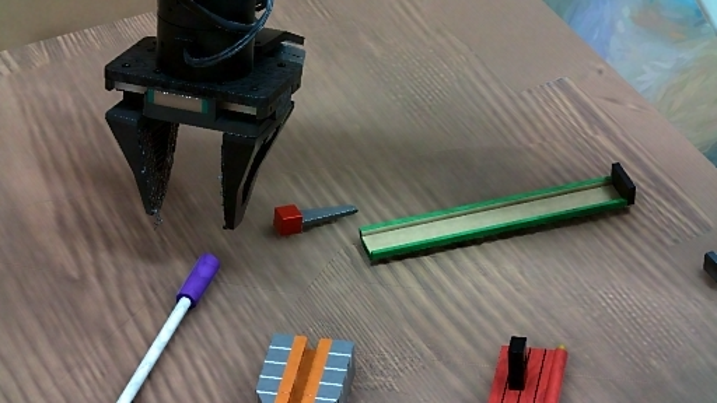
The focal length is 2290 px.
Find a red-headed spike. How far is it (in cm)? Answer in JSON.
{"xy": [286, 214], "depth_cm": 143.8}
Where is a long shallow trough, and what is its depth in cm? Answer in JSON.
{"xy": [503, 210], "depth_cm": 145.3}
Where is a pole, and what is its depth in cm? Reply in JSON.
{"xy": [185, 302], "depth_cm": 137.9}
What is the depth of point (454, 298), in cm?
139.4
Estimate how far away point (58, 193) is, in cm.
148.6
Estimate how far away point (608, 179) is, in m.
1.47
